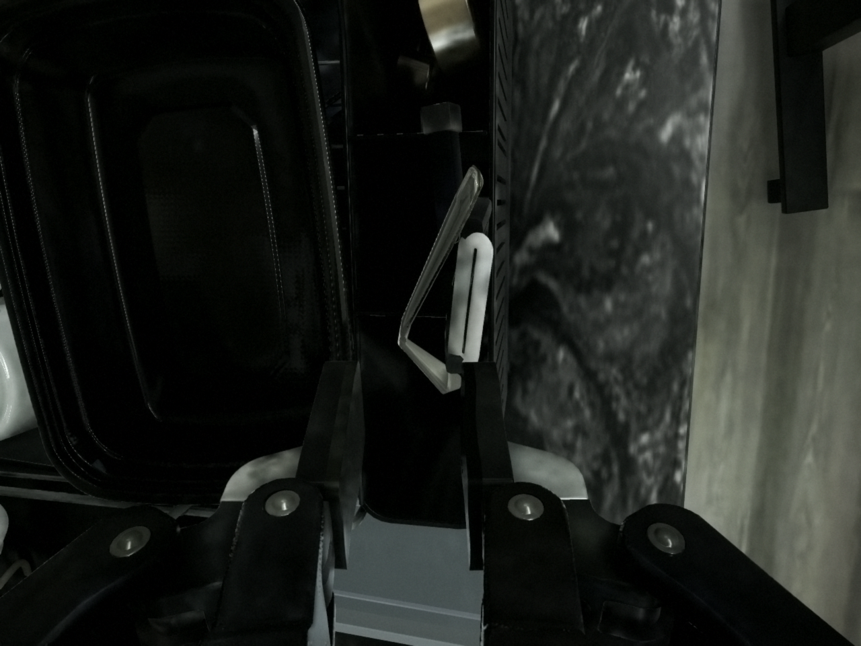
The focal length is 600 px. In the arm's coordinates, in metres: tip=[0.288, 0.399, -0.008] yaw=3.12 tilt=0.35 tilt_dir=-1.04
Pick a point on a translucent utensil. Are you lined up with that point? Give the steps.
Translucent utensil: pixel (424, 284)
Where the gripper would land: (463, 321)
Gap right in the image: about -0.015 m
Gap up in the image: about 0.013 m
Image right, in the arm's axes = (cos(yaw), sin(yaw)) = (cos(3.12), sin(3.12)) = (-1.000, 0.022)
Image up, in the arm's axes = (-sin(yaw), cos(yaw)) = (-0.022, -1.000)
Move = gap right * image right + gap up * image up = -0.015 * (-1.000, 0.022) + 0.013 * (-0.022, -1.000) = (0.015, -0.013) m
Goal = tip + move = (0.288, 0.399) + (0.015, -0.013) = (0.303, 0.386) m
Distance to move = sqrt(0.015^2 + (-0.013)^2) = 0.01985 m
Lined up (within 0.02 m)? 0.01985 < 0.02, so yes
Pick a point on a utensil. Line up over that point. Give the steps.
Utensil: pixel (469, 250)
Where the gripper would land: (463, 321)
Gap right in the image: about 0.003 m
Gap up in the image: about 0.026 m
Image right, in the arm's axes = (cos(yaw), sin(yaw)) = (cos(3.12), sin(3.12)) = (-1.000, 0.022)
Image up, in the arm's axes = (-sin(yaw), cos(yaw)) = (-0.022, -1.000)
Move = gap right * image right + gap up * image up = 0.003 * (-1.000, 0.022) + 0.026 * (-0.022, -1.000) = (-0.004, -0.026) m
Goal = tip + move = (0.288, 0.399) + (-0.004, -0.026) = (0.284, 0.373) m
Distance to move = sqrt((-0.004)^2 + (-0.026)^2) = 0.026 m
Already lined up (within 0.02 m)? 0.026 >= 0.02, so no
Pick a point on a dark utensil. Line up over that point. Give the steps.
Dark utensil: pixel (441, 122)
Where the gripper would land: (463, 321)
Gap right in the image: about -0.007 m
Gap up in the image: about 0.067 m
Image right, in the arm's axes = (cos(yaw), sin(yaw)) = (cos(3.12), sin(3.12)) = (-1.000, 0.022)
Image up, in the arm's axes = (-sin(yaw), cos(yaw)) = (-0.022, -1.000)
Move = gap right * image right + gap up * image up = -0.007 * (-1.000, 0.022) + 0.067 * (-0.022, -1.000) = (0.006, -0.067) m
Goal = tip + move = (0.288, 0.399) + (0.006, -0.067) = (0.294, 0.332) m
Distance to move = sqrt(0.006^2 + (-0.067)^2) = 0.067 m
Already lined up (within 0.02 m)? 0.067 >= 0.02, so no
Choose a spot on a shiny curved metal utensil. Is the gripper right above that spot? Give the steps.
Shiny curved metal utensil: pixel (446, 29)
Where the gripper would land: (463, 321)
Gap right in the image: about -0.017 m
Gap up in the image: about 0.114 m
Image right, in the arm's axes = (cos(yaw), sin(yaw)) = (cos(3.12), sin(3.12)) = (-1.000, 0.022)
Image up, in the arm's axes = (-sin(yaw), cos(yaw)) = (-0.022, -1.000)
Move = gap right * image right + gap up * image up = -0.017 * (-1.000, 0.022) + 0.114 * (-0.022, -1.000) = (0.014, -0.114) m
Goal = tip + move = (0.288, 0.399) + (0.014, -0.114) = (0.302, 0.285) m
Distance to move = sqrt(0.014^2 + (-0.114)^2) = 0.115 m
Lined up (within 0.02 m)? 0.115 >= 0.02, so no
